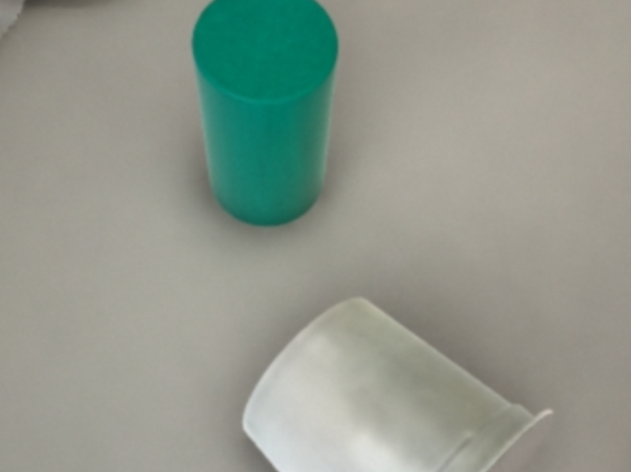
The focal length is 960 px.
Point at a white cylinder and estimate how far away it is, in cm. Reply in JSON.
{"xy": [350, 372], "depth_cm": 17.9}
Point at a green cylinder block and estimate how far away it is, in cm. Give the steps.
Location: (273, 166)
Endpoints: (200, 105), (332, 105)
Size in pixels = 332 - 200 = 132 px
Real size ~ 2.7 cm
Depth = focal length * real size / size in pixels = 960 * 2.7 / 132 = 19.6 cm
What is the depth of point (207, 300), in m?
0.22
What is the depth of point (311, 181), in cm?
22.1
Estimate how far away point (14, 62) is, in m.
0.24
